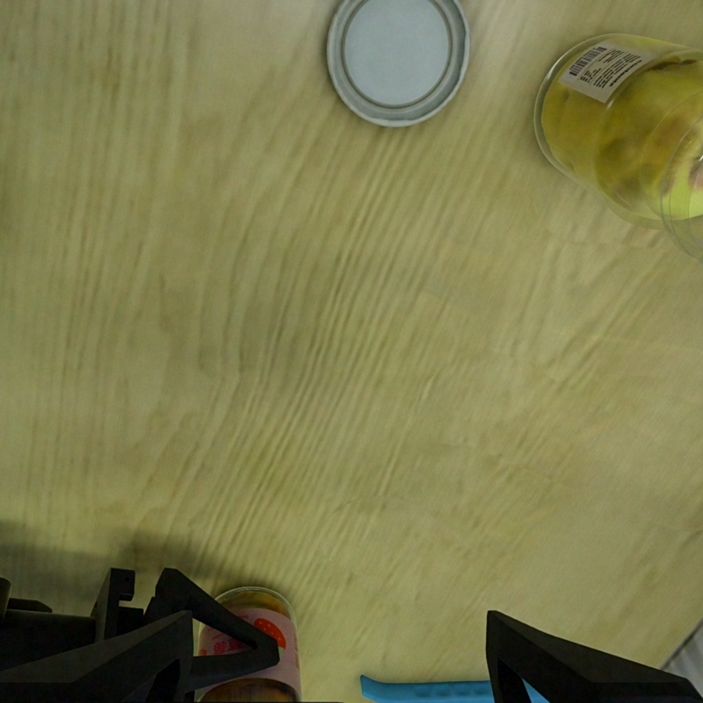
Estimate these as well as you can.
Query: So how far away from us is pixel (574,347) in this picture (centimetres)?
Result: About 36.9 cm.
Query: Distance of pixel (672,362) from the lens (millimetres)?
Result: About 381 mm.
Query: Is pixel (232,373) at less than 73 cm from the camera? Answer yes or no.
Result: Yes.
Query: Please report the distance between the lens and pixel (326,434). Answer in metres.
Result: About 0.381 m.
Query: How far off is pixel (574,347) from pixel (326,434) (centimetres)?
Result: About 14.6 cm.
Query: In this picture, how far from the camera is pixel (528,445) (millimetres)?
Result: About 402 mm.
